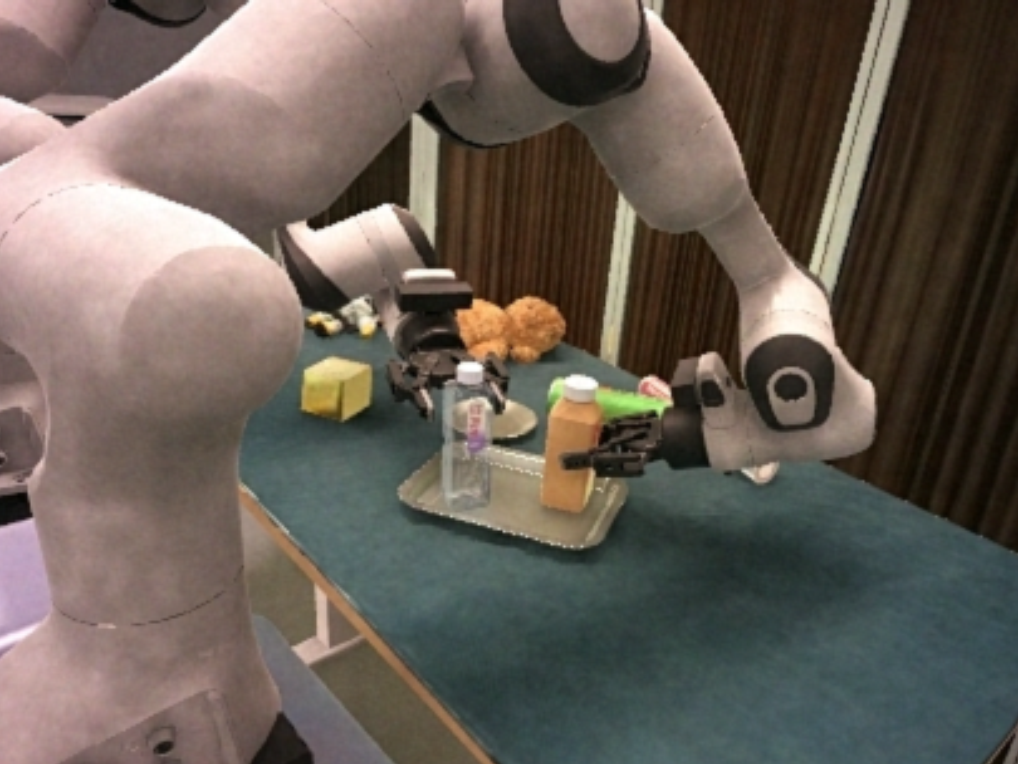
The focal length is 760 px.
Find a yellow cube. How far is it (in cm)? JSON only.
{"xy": [328, 378], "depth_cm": 104.0}
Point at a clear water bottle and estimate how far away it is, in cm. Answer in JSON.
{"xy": [461, 408], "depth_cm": 82.1}
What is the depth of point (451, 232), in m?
1.67
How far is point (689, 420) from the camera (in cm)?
82.8
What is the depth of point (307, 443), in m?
0.99
